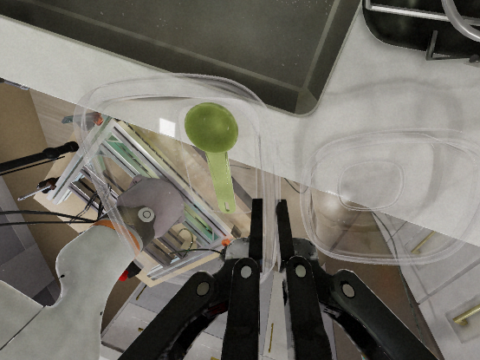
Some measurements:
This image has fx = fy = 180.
[request] right of the claw: the green measuring spoon near (216, 125)?
[reply] no
[request] How far do the arm's fingertips sit from the clear container near (400, 225)?
[reply] It's 23.1cm.
[request] How much more forward travel do the fingers need to be level with the green measuring spoon near (216, 125)?
[reply] The green measuring spoon near (216, 125) is 6.5cm ahead.
